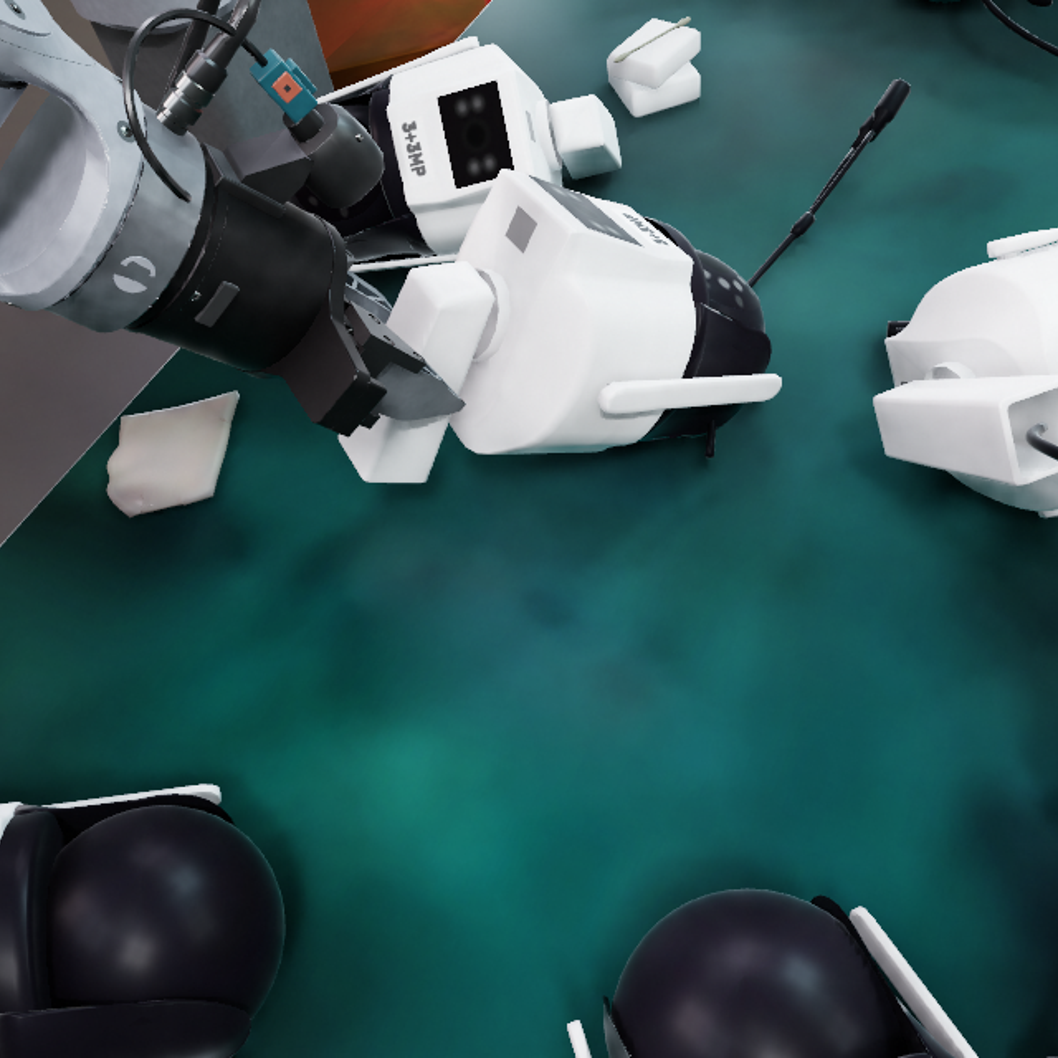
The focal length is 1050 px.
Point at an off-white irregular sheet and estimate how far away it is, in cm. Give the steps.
Location: (142, 470)
Endpoints: (107, 471), (227, 443)
Apparent size = √((227 − 107)² + (471 − 443)²) = 123 px
Physical size ≈ 7.3 cm
Depth = focal length × physical size ÷ apparent size = 1050 × 7.3 ÷ 123 = 62.3 cm
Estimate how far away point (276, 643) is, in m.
0.53
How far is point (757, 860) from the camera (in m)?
0.43
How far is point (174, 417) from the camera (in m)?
0.63
